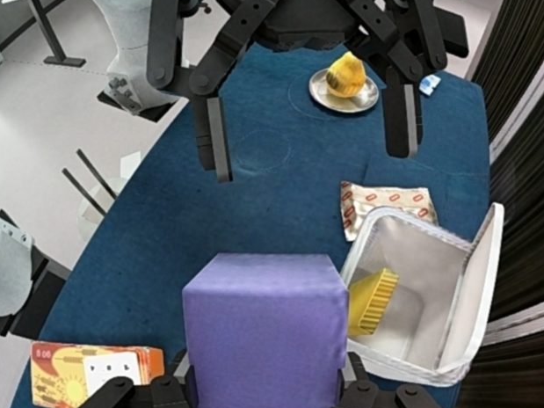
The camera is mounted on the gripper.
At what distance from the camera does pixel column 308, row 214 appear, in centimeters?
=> 46.9cm.
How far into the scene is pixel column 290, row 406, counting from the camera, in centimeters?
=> 12.4cm.
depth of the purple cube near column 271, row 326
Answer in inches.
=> 4.8in.
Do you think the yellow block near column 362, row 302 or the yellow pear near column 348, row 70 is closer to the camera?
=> The yellow block.
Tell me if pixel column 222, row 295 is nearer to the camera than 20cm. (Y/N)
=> Y.
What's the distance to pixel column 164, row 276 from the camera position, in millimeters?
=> 429mm.
